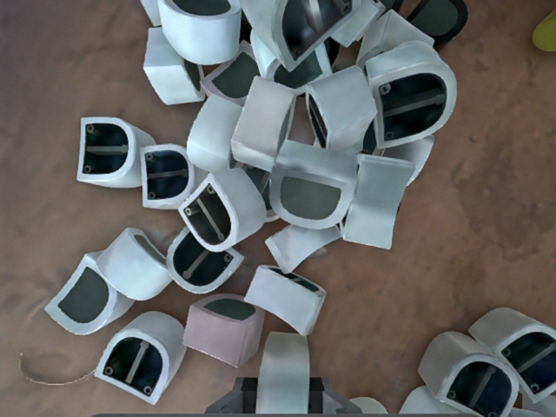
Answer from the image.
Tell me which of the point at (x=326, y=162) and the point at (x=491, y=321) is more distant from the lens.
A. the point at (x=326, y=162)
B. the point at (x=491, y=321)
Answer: B
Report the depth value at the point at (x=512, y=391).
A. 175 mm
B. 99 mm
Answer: A
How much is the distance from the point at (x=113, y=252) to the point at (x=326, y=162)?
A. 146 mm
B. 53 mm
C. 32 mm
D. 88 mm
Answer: A
